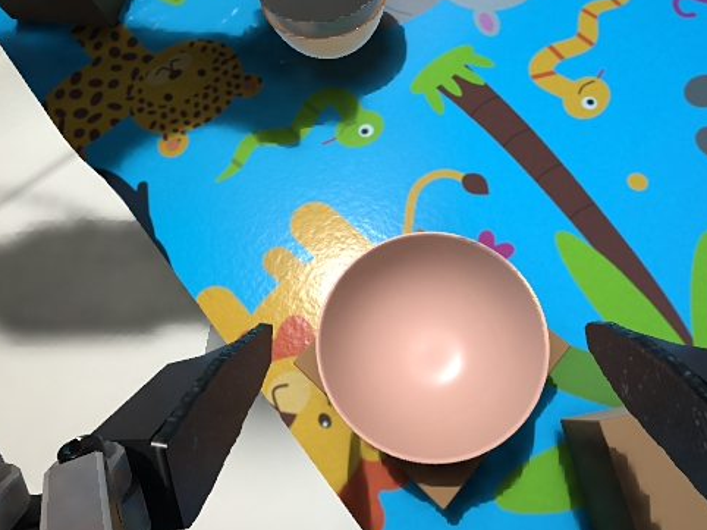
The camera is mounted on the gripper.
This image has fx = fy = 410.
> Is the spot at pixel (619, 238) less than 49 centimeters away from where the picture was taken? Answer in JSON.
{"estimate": true}
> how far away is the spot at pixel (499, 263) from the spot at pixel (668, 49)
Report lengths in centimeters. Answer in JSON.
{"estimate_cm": 23.4}
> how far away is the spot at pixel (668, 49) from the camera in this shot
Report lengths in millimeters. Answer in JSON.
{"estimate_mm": 257}
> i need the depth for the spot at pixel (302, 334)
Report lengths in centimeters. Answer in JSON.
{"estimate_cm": 22.5}
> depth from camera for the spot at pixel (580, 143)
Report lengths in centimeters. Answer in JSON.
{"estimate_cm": 24.2}
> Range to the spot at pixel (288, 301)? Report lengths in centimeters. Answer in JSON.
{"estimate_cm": 23.3}
